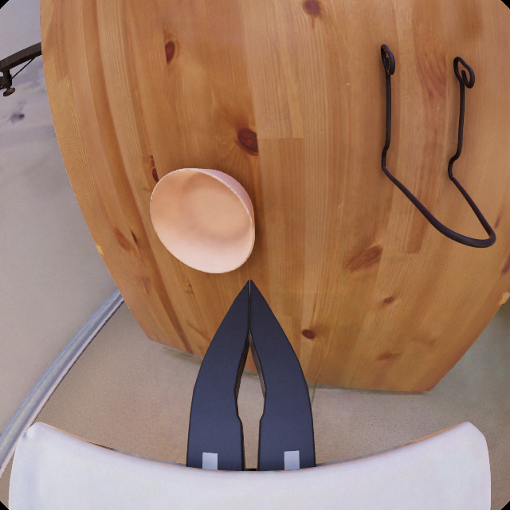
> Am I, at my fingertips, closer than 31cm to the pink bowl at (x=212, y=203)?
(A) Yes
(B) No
A
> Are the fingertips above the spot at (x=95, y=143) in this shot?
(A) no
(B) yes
A
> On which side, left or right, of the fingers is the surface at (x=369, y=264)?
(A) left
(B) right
B
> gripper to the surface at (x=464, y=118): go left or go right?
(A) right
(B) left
A
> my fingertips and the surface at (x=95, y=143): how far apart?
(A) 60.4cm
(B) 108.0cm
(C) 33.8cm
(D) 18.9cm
C
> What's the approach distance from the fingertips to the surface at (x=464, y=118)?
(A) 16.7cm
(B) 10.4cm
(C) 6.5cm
B
